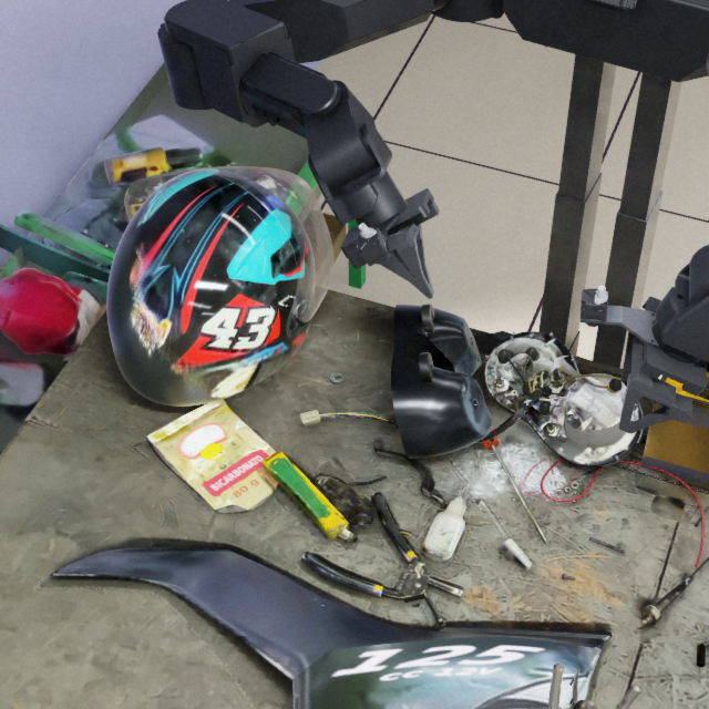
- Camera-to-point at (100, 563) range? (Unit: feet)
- 5.5 ft
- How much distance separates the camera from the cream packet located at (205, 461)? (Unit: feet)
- 5.8 ft
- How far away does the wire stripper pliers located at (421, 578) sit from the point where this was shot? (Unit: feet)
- 5.4 ft
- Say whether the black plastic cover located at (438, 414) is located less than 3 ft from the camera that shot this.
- no
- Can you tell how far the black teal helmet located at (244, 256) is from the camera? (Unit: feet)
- 5.6 ft
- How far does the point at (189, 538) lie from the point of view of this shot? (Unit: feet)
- 5.6 ft
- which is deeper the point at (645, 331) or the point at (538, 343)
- the point at (538, 343)
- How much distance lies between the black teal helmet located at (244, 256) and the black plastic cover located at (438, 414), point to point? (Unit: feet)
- 0.9 ft
